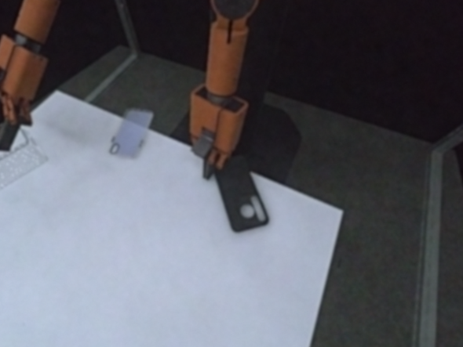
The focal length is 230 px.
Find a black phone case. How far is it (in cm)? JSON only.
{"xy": [238, 182], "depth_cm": 49.9}
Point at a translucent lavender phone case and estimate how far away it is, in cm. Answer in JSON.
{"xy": [136, 120], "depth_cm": 61.2}
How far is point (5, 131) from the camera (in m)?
0.42
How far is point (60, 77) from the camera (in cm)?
167.6
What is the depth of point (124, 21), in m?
1.58
